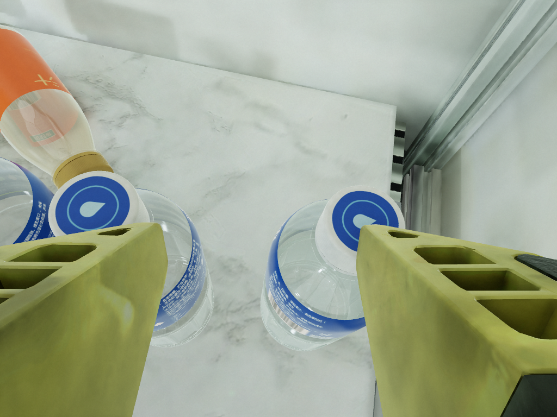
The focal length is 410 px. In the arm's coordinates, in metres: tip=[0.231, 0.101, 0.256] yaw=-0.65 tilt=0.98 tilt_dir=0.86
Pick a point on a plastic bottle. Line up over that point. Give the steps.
Plastic bottle: pixel (26, 99)
Where the gripper would land: (246, 340)
Offset right in the picture ~ -0.163 m
Offset up in the picture ~ 0.158 m
Picture right, in the arm's axes = (cos(yaw), sin(yaw)) = (cos(-0.65), sin(-0.65)) = (0.796, -0.605)
Picture up, in the arm's axes = (-sin(yaw), cos(yaw)) = (0.605, 0.796)
Move = offset right * picture right + offset up * picture up = -0.163 * (0.796, -0.605) + 0.158 * (0.605, 0.796) = (-0.034, 0.224) m
New position = tip + move = (0.231, 0.101) + (-0.034, 0.224) = (0.197, 0.325) m
Length of the move = sqrt((-0.034)**2 + 0.224**2) = 0.227 m
Lined up before moving (within 0.02 m)? 0.227 >= 0.02, so no
